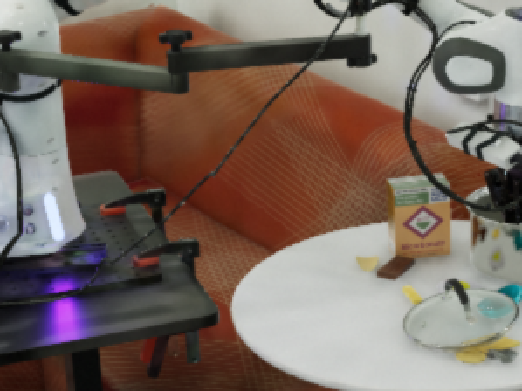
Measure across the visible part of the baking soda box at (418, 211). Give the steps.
Physical span ≈ 12.8 cm
Edge pixels: (417, 176), (420, 257)
Apparent span = √((420 − 417)² + (257 − 176)²) = 81 px
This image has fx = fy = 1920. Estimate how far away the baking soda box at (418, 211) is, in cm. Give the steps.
Distance from the camera = focal length × physical span ÷ apparent span = 1920 × 12.8 ÷ 81 = 303.4 cm
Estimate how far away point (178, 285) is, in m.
2.85
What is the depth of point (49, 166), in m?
2.84
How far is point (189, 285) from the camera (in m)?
2.85
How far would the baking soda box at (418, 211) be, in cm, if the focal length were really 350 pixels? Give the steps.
Distance from the camera = focal length × physical span ÷ apparent span = 350 × 12.8 ÷ 81 = 55.3 cm
